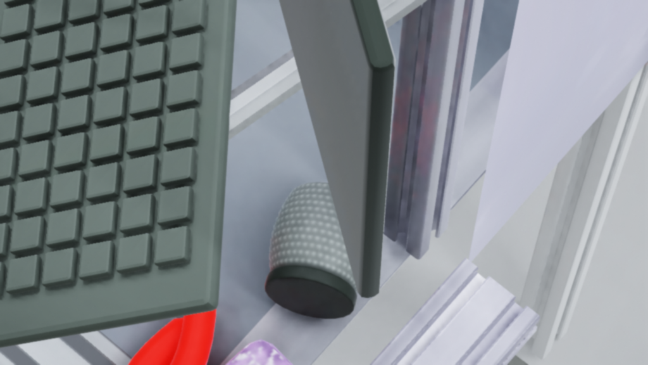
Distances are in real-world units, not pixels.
The vector from the spot at pixel (x=96, y=64) to the spot at pixel (x=510, y=148) has a length of 0.39 m.
The spot at pixel (x=183, y=80) lies at roughly 1.00 m from the camera.
The z-distance from the camera to the spot at pixel (x=289, y=248) is 1.34 m.
Taking the spot at pixel (x=96, y=64) as the reference, the spot at pixel (x=226, y=306) is farther away by 0.35 m.
Between the spot at pixel (x=510, y=148) and the spot at pixel (x=62, y=9), the more distant from the lens is the spot at pixel (x=510, y=148).
In this image, the depth of the spot at pixel (x=144, y=91) is roughly 1.01 m.
The actual distance between the spot at pixel (x=226, y=306) and the spot at pixel (x=289, y=248) is close to 0.07 m.
